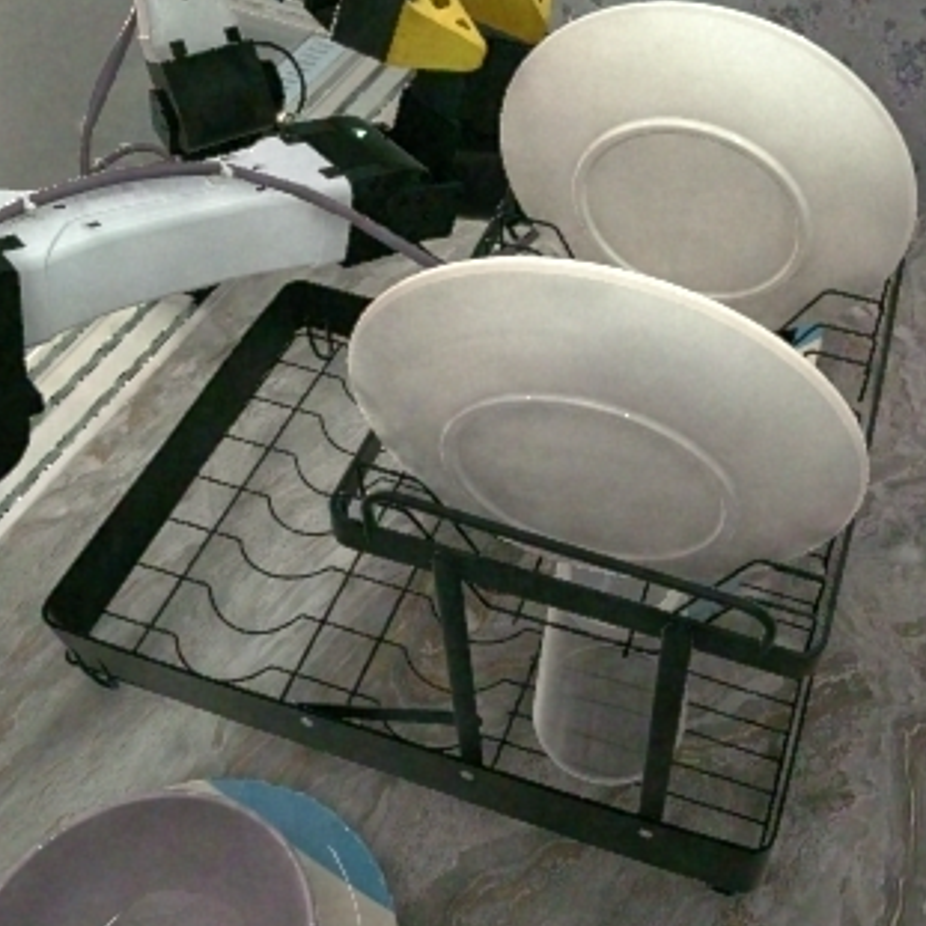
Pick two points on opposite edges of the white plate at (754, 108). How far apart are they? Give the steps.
Physical span ≈ 19.2 cm
Edge pixels: (512, 81), (913, 228)
Span in pixels = √((913 − 512)² + (228 − 81)²) = 427 px
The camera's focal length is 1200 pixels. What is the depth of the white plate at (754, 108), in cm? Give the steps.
Depth = focal length × physical span / span in pixels = 1200 × 19.2 / 427 = 54.0 cm
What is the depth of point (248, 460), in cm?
80.2
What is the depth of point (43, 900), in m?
0.563
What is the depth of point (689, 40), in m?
0.489
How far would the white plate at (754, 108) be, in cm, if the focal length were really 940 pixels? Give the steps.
Depth = focal length × physical span / span in pixels = 940 × 19.2 / 427 = 42.3 cm
